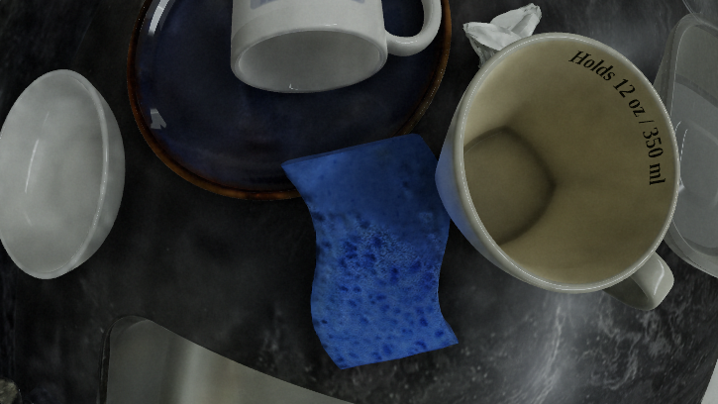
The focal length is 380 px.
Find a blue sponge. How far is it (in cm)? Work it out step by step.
Location: (353, 314)
Endpoints: (314, 263), (447, 237)
Span in the image = √((447 - 314)² + (263 - 237)²) = 136 px
Actual span ≈ 6.6 cm
Distance = focal length × actual span / span in the image = 380 × 6.6 / 136 = 18.4 cm
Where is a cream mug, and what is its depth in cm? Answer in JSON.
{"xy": [551, 111], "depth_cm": 18.0}
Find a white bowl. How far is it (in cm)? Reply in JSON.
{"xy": [36, 199], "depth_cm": 20.2}
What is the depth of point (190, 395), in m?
0.326
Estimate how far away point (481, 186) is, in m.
0.216
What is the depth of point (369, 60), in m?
0.204
